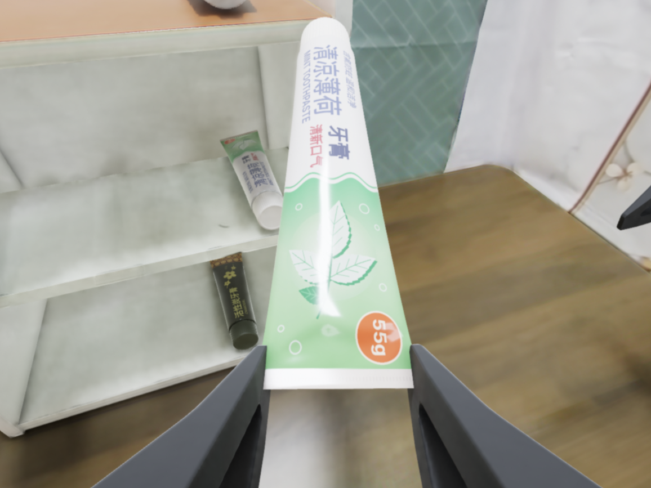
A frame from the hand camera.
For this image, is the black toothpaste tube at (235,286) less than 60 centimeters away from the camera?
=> Yes.
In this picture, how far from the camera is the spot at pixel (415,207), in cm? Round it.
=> 62 centimeters.
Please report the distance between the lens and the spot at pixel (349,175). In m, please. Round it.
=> 0.13 meters.
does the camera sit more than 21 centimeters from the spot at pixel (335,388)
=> No.
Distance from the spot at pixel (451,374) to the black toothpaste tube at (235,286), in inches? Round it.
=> 15 inches.
